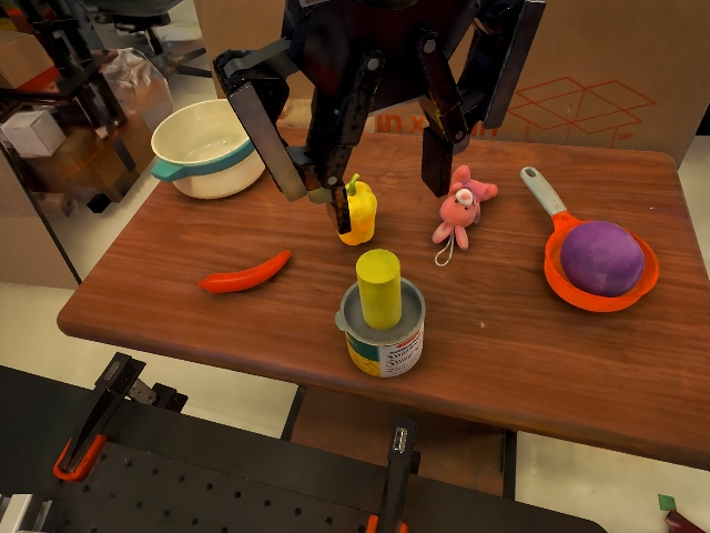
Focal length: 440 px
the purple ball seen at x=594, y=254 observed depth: 351 mm.
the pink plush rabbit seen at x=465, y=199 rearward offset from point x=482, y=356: 67 mm.
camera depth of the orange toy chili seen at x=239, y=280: 417 mm.
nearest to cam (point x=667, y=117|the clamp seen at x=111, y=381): The clamp seen at x=111, y=381.
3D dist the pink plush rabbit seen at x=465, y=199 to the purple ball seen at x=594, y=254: 128 mm.
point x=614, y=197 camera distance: 461 mm.
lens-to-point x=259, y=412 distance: 1142 mm.
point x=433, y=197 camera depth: 487 mm.
